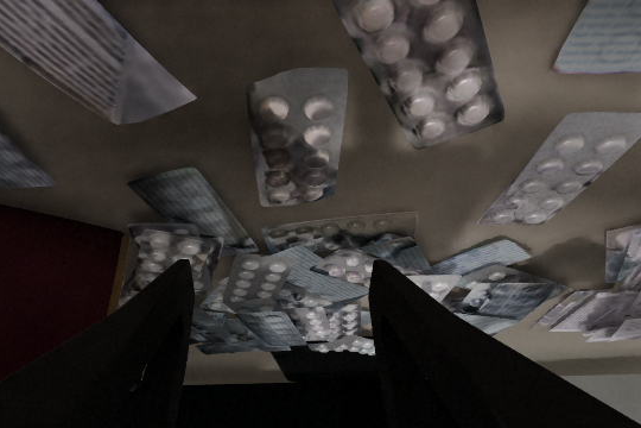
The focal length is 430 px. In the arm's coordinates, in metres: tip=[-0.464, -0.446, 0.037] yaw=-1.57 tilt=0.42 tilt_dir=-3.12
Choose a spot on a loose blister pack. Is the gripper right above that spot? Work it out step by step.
Loose blister pack: pixel (289, 152)
Where the gripper would land: (278, 113)
Gap right in the image ≈ 0.004 m
Gap up in the image ≈ -0.024 m
Image right, in the arm's axes = (cos(yaw), sin(yaw)) = (cos(-1.57), sin(-1.57)) = (0.001, -1.000)
Image up, in the arm's axes = (-sin(yaw), cos(yaw)) = (1.000, 0.001)
Move = gap right × image right + gap up × image up = 0.004 × (0.001, -1.000) + (-0.024) × (1.000, 0.001) = (-0.024, -0.004) m
Target = tip + move = (-0.464, -0.446) + (-0.024, -0.004) = (-0.488, -0.450) m
Length of the move = √((-0.024)² + (-0.004)²) = 0.024 m
Lined up (within 0.02 m)? 0.024 ≥ 0.02, so no
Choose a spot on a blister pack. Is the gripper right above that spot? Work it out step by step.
Blister pack: pixel (249, 282)
Where the gripper would land: (278, 113)
Gap right in the image ≈ -0.018 m
Gap up in the image ≈ -0.133 m
Image right, in the arm's axes = (cos(yaw), sin(yaw)) = (cos(-1.57), sin(-1.57)) = (0.001, -1.000)
Image up, in the arm's axes = (-sin(yaw), cos(yaw)) = (1.000, 0.001)
Move = gap right × image right + gap up × image up = -0.018 × (0.001, -1.000) + (-0.133) × (1.000, 0.001) = (-0.133, 0.018) m
Target = tip + move = (-0.464, -0.446) + (-0.133, 0.018) = (-0.597, -0.428) m
Length of the move = √((-0.133)² + 0.018²) = 0.134 m
Lined up (within 0.02 m)? 0.134 ≥ 0.02, so no
